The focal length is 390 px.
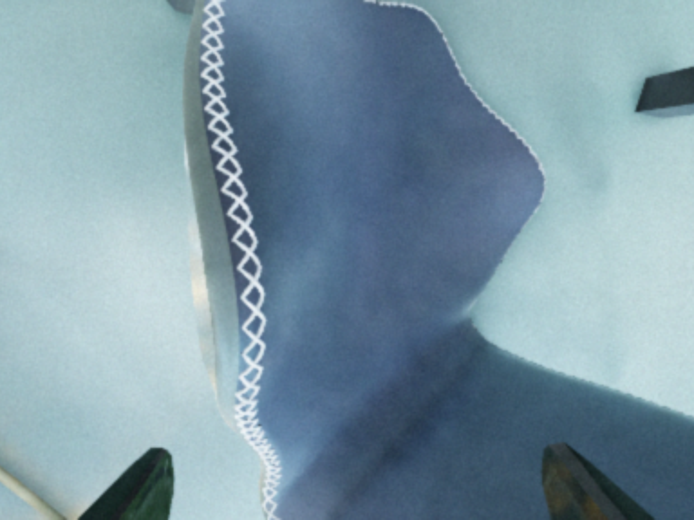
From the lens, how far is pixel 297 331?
0.760 ft

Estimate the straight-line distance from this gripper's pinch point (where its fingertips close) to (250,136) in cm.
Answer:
15.9

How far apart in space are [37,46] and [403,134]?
406 millimetres

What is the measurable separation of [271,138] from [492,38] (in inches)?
15.02

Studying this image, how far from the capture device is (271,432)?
0.218m

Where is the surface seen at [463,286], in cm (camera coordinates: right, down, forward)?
(14.3, 3.2, 47.3)

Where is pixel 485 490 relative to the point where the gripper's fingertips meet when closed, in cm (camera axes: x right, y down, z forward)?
(10.9, 13.1, 22.2)

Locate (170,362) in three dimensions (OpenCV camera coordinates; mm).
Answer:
(-238, 138, 522)

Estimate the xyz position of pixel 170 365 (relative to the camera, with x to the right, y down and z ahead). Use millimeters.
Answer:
(-239, 143, 523)

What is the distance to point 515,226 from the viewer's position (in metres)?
0.490

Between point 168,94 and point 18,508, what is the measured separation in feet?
2.036

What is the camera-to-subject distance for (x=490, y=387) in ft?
1.434

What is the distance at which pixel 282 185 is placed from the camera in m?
0.210

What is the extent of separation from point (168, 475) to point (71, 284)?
0.499 m

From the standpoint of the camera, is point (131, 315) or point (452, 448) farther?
point (131, 315)

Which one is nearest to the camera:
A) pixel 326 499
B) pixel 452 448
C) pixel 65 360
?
pixel 326 499

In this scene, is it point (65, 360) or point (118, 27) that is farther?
point (65, 360)

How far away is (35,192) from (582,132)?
0.679m

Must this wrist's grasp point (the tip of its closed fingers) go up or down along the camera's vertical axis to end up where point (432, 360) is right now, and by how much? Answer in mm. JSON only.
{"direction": "down", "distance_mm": 63}

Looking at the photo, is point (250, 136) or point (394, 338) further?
point (394, 338)

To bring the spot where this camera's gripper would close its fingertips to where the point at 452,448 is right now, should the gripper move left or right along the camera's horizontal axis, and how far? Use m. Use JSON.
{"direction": "right", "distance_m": 0.093}

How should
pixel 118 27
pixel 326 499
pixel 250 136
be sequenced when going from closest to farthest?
pixel 250 136
pixel 326 499
pixel 118 27

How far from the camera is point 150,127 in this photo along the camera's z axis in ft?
1.465

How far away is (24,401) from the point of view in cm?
51.5

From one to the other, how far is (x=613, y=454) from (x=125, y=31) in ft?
2.116

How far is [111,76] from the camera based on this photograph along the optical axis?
0.429m

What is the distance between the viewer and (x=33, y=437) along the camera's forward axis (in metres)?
0.529
